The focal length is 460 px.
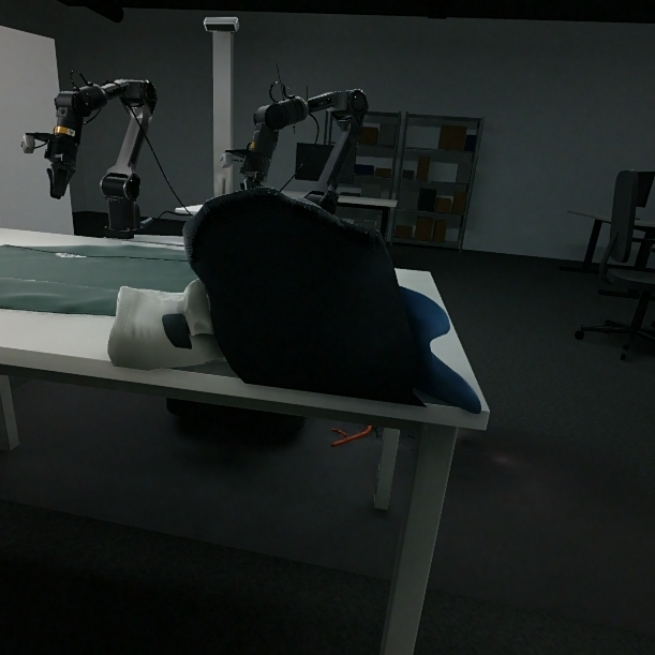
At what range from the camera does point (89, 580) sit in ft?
3.604

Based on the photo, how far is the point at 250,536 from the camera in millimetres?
1270

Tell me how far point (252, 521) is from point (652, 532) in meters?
1.233

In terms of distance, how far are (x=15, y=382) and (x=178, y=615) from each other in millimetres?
1469

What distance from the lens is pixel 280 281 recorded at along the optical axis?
48.7 cm

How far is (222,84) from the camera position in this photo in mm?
1273

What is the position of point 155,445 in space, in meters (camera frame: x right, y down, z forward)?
(-0.618, 0.426, 1.634)

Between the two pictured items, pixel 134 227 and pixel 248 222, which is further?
pixel 134 227

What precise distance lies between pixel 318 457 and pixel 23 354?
3.983 ft

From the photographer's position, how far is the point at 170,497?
1.387 metres

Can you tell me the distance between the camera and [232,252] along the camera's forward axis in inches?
19.05

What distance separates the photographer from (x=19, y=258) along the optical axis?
101.2 centimetres

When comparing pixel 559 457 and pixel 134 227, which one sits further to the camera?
pixel 559 457

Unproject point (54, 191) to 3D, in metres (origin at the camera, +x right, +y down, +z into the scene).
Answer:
(-0.667, -0.332, 1.104)

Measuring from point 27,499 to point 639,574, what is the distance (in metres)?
1.754

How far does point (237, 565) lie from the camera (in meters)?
1.177

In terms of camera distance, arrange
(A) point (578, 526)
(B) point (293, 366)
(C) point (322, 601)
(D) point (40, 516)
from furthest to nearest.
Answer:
(A) point (578, 526), (D) point (40, 516), (C) point (322, 601), (B) point (293, 366)
